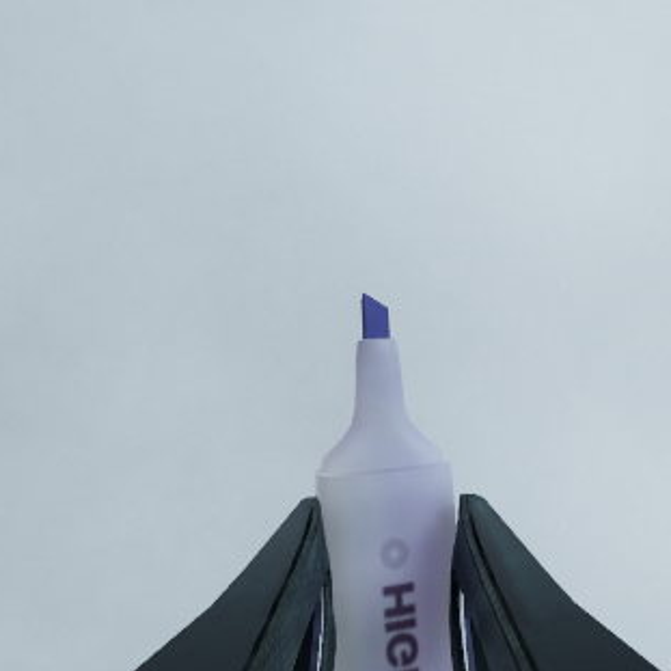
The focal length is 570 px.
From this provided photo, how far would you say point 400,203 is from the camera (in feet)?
0.724

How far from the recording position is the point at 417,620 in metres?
0.093

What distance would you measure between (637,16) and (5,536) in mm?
320

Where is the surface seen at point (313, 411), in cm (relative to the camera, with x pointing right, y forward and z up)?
(-0.5, 20.8, -2.8)

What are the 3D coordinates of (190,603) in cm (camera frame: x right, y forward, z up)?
(-4.6, 19.4, -9.0)

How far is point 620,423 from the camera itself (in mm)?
231

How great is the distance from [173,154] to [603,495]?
0.695ft

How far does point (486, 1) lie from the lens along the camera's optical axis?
0.236 meters

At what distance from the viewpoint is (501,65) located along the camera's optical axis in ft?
0.769

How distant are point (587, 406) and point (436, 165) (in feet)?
0.384

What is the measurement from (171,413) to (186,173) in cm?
8.2

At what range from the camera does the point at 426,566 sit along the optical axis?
0.307 ft

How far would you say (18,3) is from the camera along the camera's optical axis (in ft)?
0.664

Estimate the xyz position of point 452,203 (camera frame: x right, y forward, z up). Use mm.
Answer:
(48, 225, 51)

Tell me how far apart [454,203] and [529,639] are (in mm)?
192

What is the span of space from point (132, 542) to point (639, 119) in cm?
26.5

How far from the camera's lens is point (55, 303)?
196mm

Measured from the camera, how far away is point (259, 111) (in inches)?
8.42
